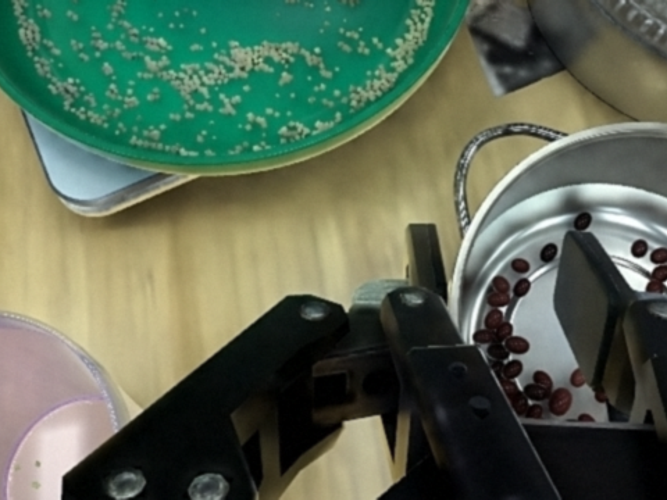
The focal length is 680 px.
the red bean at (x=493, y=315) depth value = 9.2 inches.
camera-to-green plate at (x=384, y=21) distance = 10.0 inches.
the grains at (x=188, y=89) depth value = 9.5 inches.
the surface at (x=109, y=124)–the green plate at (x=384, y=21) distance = 4.2 inches.
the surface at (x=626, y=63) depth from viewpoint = 9.7 inches.
